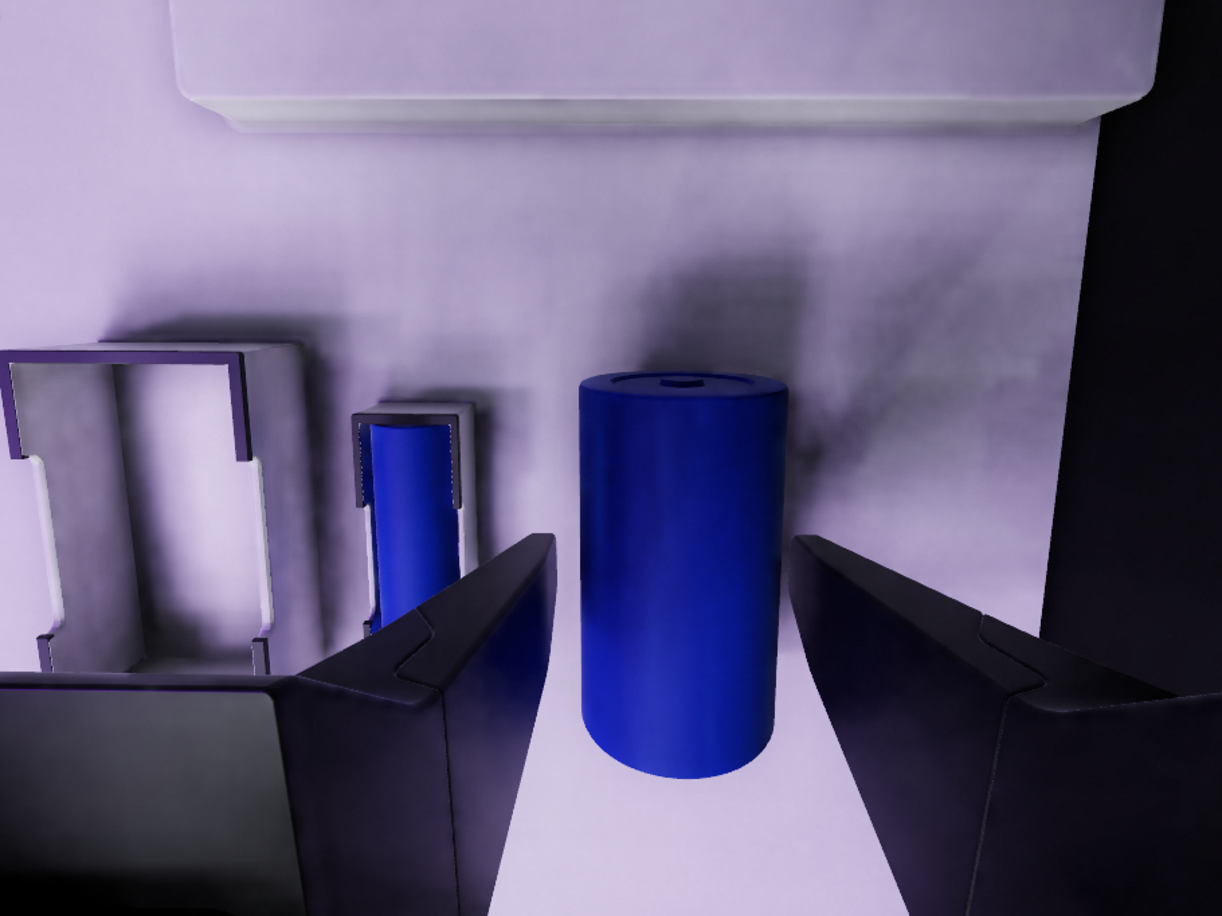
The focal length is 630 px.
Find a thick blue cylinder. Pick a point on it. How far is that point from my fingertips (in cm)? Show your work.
Where the fingertips would meet: pixel (672, 565), depth ≈ 10.7 cm
Thick blue cylinder: pixel (680, 703), depth ≈ 9.2 cm
Forward = object depth - fingertip depth = 9.2 - 10.7 = -1.5 cm
Right of the fingertips ≈ 0.0 cm
Down from the fingertips ≈ 1.6 cm
Straight-line distance = sqrt(forward^2 + right^2 + down^2) = sqrt((-1.5)^2 + 0.0^2 + 1.6^2) = 2.2 cm
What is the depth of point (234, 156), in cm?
11.3
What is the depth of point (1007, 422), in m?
0.118
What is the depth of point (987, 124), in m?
0.109
